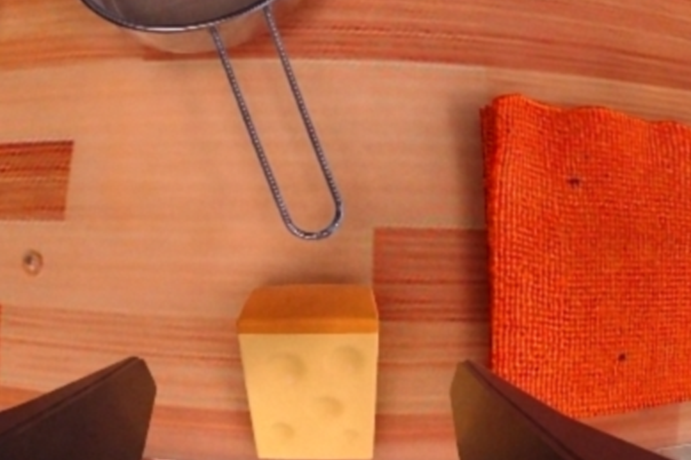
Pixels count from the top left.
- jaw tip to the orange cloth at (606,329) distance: 4.7 inches
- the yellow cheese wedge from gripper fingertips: 1.5 inches
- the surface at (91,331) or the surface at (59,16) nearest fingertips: the surface at (91,331)
